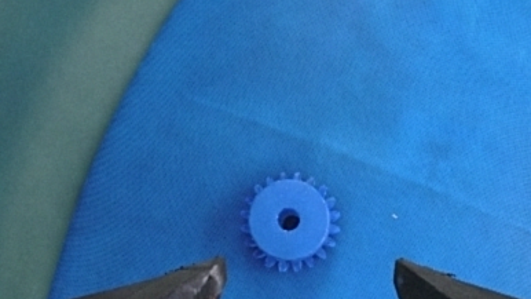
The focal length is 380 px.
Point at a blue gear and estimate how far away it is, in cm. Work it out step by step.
Location: (262, 228)
Edges: (247, 221), (331, 221)
Apparent size = 331 - 247 = 84 px
Physical size: about 5.1 cm
Depth = focal length * physical size / apparent size = 380 * 5.1 / 84 = 23.1 cm
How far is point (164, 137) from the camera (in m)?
0.28
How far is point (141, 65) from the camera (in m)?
0.29
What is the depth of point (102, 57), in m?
0.26
